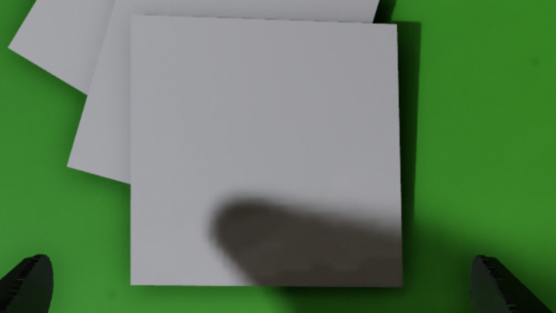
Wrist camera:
depth reading for the paper label near <248, 174> (inches) = 4.8
lens-to-pixel <249, 306> distance (inches) = 4.9
pixel <5, 121> depth (from camera) (inches) = 5.1
estimated depth of pixel <123, 36> (inches) = 4.9
viewer distance to pixel <136, 109> (inches) = 4.8
